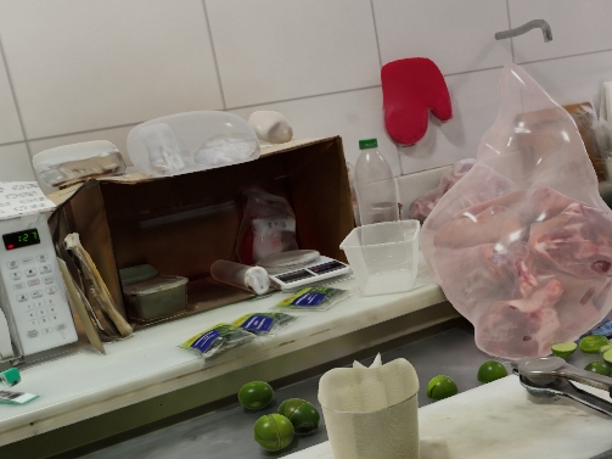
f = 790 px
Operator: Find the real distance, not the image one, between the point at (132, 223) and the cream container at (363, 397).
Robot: Approximately 0.97 m.
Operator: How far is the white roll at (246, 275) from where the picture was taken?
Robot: Approximately 1.62 m.
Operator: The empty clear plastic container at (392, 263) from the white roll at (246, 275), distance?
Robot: Approximately 0.32 m.
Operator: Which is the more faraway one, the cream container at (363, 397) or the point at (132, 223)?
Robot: The point at (132, 223).
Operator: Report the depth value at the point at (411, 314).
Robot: Approximately 1.53 m.
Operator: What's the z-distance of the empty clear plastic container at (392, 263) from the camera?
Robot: Approximately 1.46 m.
